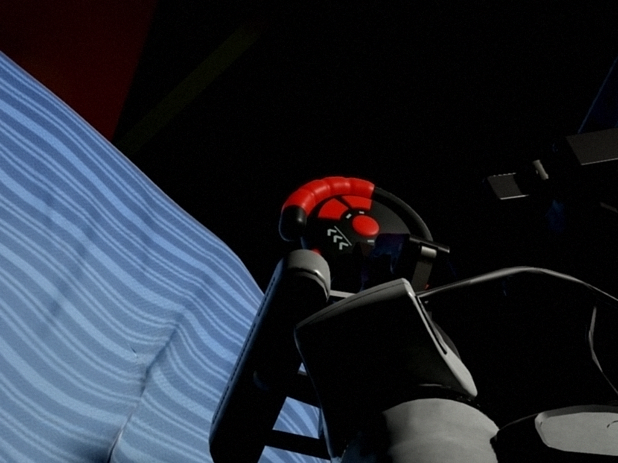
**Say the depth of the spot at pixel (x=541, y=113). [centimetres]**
224 centimeters

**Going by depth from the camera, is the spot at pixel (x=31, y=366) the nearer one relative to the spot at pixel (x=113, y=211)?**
yes

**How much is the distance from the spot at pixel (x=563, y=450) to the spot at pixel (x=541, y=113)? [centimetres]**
139 centimeters

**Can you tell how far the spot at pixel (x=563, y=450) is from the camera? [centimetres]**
89 centimeters

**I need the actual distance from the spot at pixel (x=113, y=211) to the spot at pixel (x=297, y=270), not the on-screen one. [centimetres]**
79 centimeters

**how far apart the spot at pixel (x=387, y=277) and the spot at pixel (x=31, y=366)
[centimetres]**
47 centimeters

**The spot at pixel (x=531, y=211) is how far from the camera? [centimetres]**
231 centimeters

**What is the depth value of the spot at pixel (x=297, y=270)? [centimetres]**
98 centimeters

